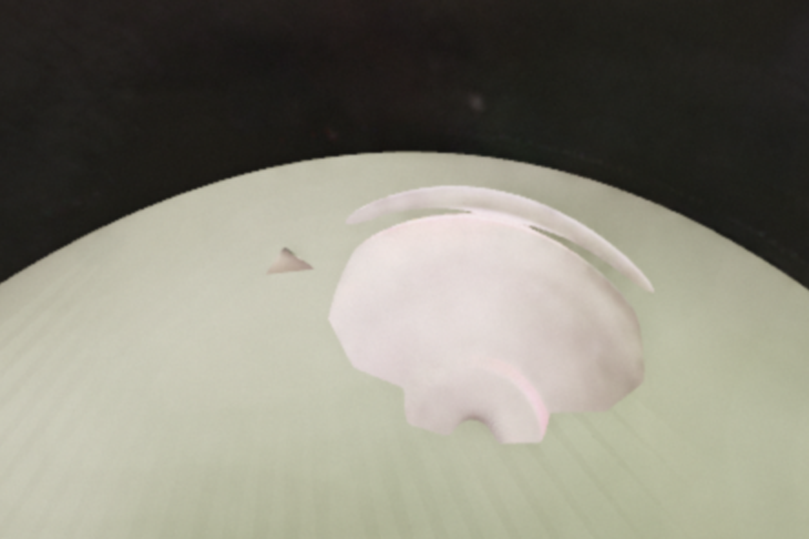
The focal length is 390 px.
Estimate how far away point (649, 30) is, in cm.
8.9
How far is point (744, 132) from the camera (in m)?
0.09
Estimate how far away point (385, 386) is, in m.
0.08
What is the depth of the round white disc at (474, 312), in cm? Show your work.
Physical size ≈ 6.5 cm
Edges: (335, 291), (641, 339)
Size in the image = √((641 - 335)² + (339 - 291)²) = 310 px
Distance = focal length · physical size / size in the image = 390 · 6.5 / 310 = 8.2 cm
